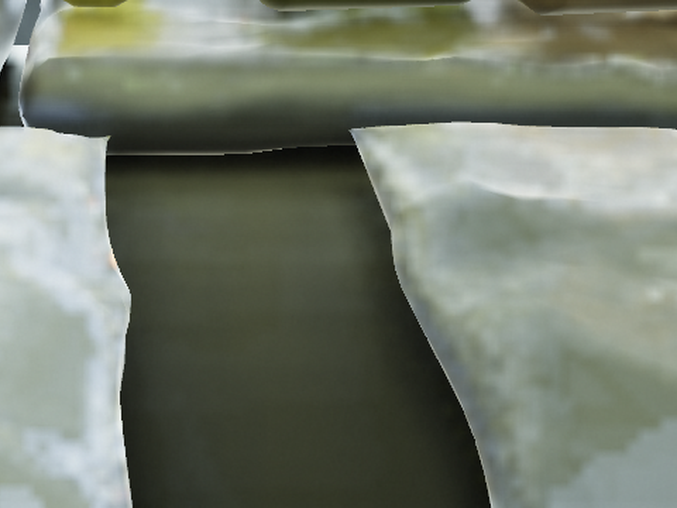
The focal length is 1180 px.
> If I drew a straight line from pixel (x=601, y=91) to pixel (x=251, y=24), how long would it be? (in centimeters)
It comes to 7.3 centimeters.
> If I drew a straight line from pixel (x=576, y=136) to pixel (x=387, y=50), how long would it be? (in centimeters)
It comes to 4.4 centimeters.
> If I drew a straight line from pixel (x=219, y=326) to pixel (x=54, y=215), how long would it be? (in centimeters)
It comes to 3.0 centimeters.
